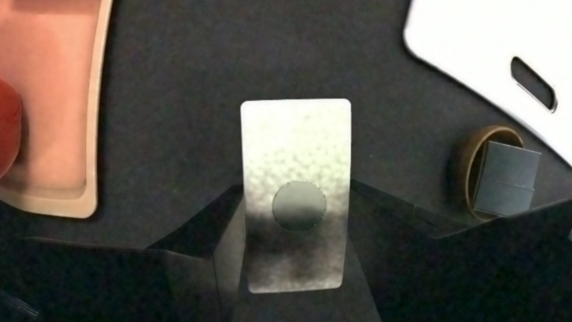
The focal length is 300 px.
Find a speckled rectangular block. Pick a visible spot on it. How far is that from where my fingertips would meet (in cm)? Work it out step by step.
Where the fingertips would meet: at (289, 195), depth ~ 10.9 cm
Speckled rectangular block: at (284, 171), depth ~ 9.5 cm
Ahead = object depth - fingertip depth = 9.5 - 10.9 = -1.4 cm
Right of the fingertips ~ -0.3 cm
Down from the fingertips ~ -1.1 cm
Distance = sqrt(ahead**2 + right**2 + down**2) = sqrt((-1.4)**2 + (-0.3)**2 + (-1.1)**2) = 1.8 cm
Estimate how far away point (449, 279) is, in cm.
4.5
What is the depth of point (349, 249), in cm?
18.6
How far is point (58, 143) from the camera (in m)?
0.18
